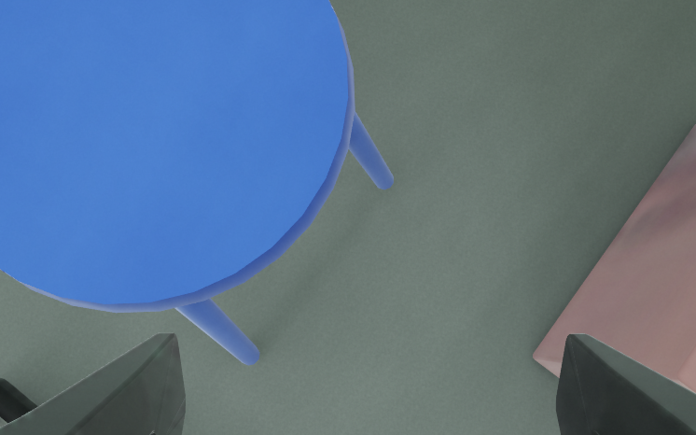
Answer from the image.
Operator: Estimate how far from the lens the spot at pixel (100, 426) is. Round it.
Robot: 0.07 meters
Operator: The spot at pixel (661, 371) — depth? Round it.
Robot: 0.52 meters
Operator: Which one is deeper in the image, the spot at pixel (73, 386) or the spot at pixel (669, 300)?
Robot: The spot at pixel (669, 300)
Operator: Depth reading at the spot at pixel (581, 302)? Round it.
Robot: 0.84 meters
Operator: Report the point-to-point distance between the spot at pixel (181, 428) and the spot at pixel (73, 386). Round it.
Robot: 0.03 meters
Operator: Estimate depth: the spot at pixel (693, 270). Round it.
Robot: 0.59 meters
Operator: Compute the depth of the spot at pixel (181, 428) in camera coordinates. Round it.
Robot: 0.11 meters
